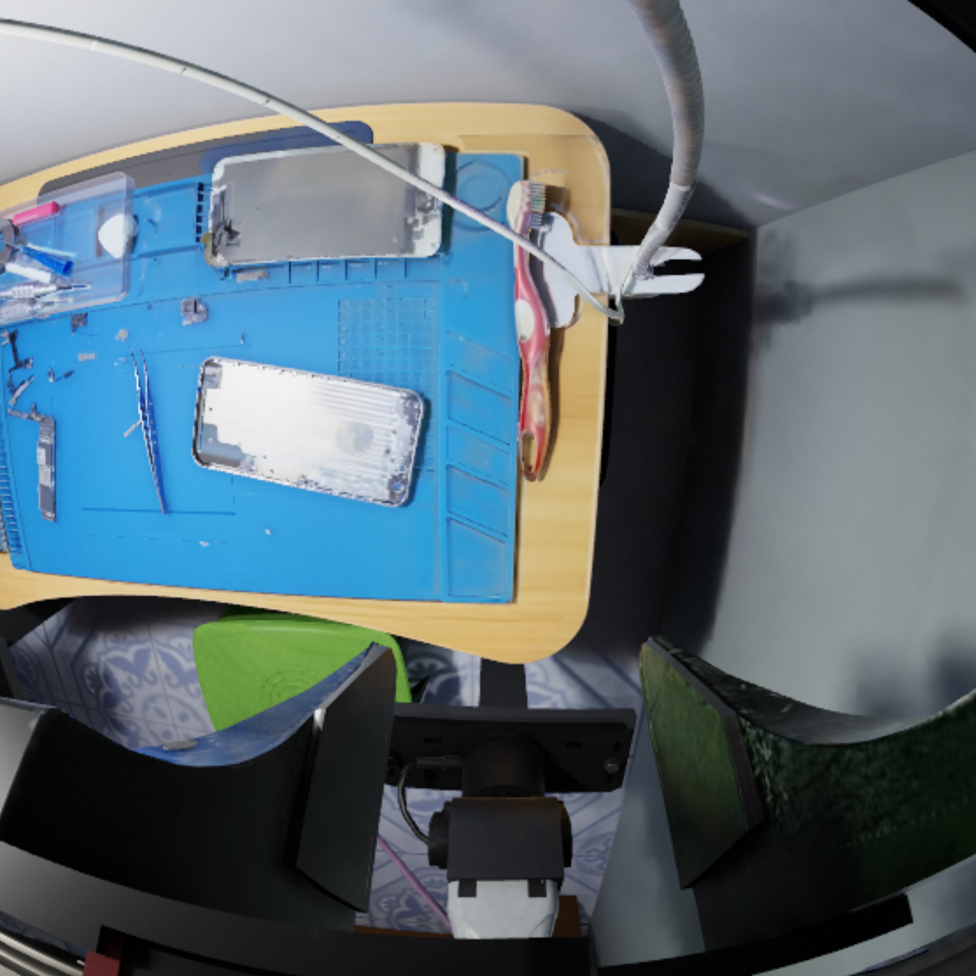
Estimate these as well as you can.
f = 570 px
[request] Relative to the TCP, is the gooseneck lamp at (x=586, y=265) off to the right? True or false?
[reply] true
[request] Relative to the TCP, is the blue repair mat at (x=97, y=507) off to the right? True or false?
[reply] false
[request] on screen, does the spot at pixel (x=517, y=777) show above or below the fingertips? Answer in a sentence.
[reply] The spot at pixel (x=517, y=777) appears below the fingertips in the image.
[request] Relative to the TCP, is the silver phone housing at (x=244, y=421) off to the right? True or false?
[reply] false
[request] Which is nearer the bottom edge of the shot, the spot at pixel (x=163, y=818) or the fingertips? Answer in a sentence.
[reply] The spot at pixel (x=163, y=818) is nearer the bottom of the shot than the fingertips.
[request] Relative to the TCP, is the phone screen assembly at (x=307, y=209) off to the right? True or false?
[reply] false
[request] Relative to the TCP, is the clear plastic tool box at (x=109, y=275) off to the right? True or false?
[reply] false
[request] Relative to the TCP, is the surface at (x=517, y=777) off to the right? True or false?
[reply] true
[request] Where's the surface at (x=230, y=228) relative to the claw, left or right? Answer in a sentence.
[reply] I'd say left.
